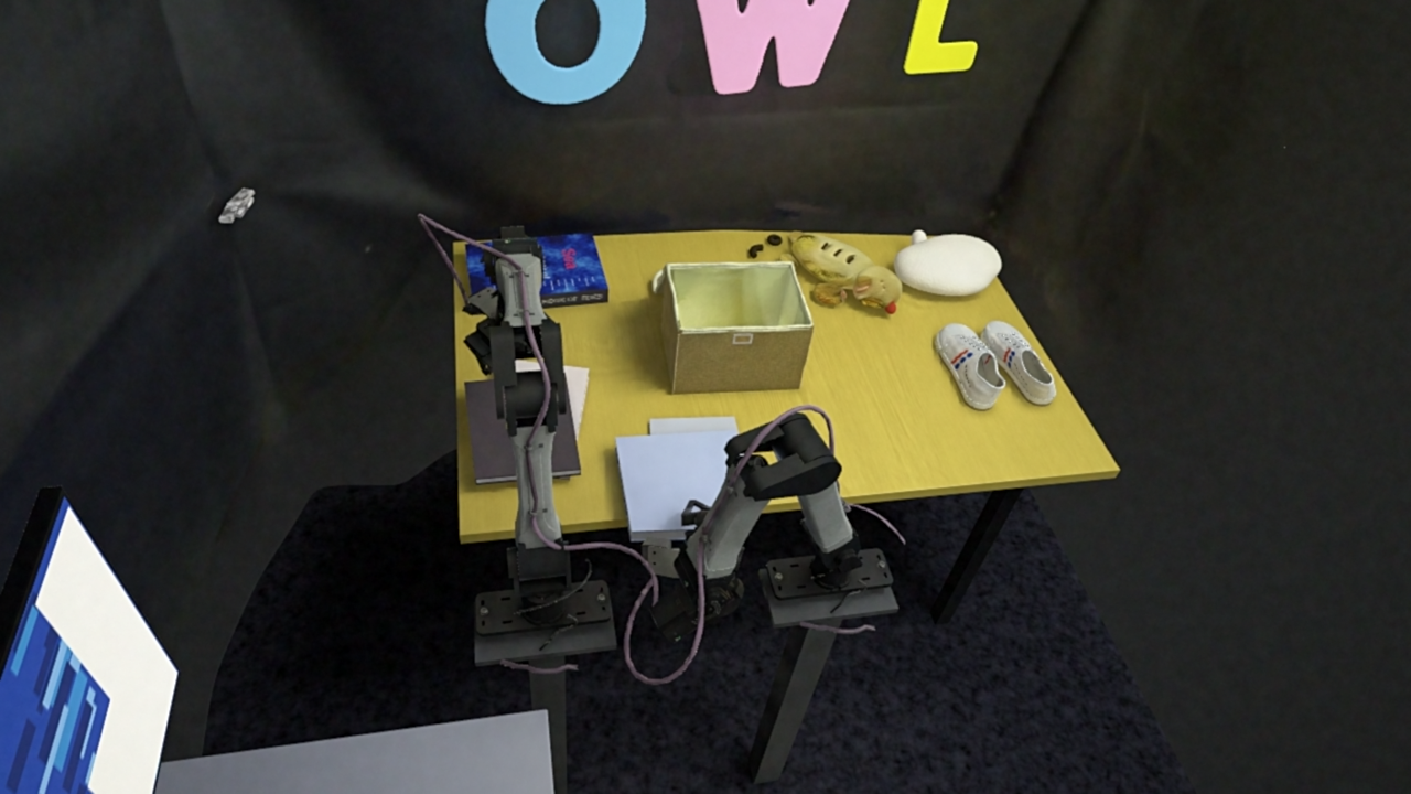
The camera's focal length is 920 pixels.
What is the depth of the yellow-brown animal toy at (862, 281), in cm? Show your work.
Physical size ≈ 23.7 cm
Endpoints: (800, 262), (901, 293)
Size in the image = √((901 - 800)² + (293 - 262)²) = 106 px
Distance from the camera = focal length · physical size / size in the image = 920 · 23.7 / 106 = 205.7 cm
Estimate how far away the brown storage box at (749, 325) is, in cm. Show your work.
Physical size ≈ 31.0 cm
Endpoints: (661, 329), (813, 323)
Size in the image = √((813 - 661)² + (329 - 323)²) = 152 px
Distance from the camera = focal length · physical size / size in the image = 920 · 31.0 / 152 = 187.6 cm
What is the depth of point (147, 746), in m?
0.997
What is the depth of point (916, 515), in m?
2.580
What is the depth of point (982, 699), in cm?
220.9
